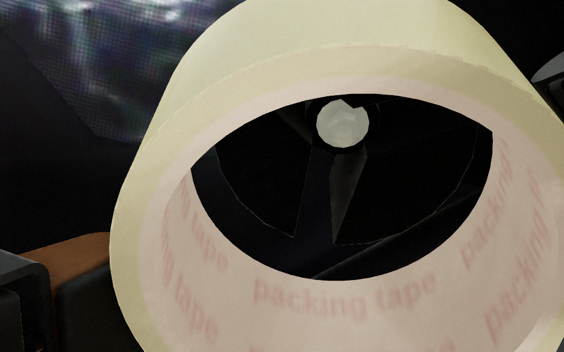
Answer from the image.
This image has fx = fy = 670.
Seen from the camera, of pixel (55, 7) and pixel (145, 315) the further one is pixel (55, 7).
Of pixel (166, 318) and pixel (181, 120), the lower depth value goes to pixel (181, 120).
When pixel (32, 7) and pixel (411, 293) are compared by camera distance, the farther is pixel (32, 7).
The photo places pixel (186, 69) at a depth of 5.4 inches.
